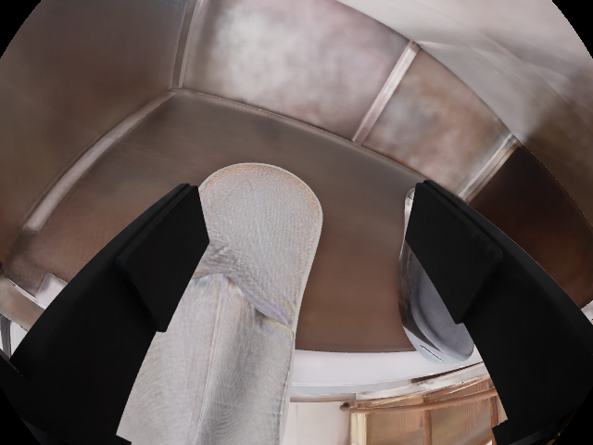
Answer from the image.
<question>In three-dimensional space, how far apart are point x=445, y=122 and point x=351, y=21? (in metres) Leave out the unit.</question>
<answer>0.275</answer>
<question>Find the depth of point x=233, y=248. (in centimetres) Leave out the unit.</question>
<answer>16.5</answer>
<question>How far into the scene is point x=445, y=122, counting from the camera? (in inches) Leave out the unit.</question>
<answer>15.2</answer>
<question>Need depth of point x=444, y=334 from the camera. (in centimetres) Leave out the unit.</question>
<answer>16.0</answer>
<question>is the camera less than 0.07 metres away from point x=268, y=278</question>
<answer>no</answer>
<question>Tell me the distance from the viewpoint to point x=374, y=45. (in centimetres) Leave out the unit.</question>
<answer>29.7</answer>
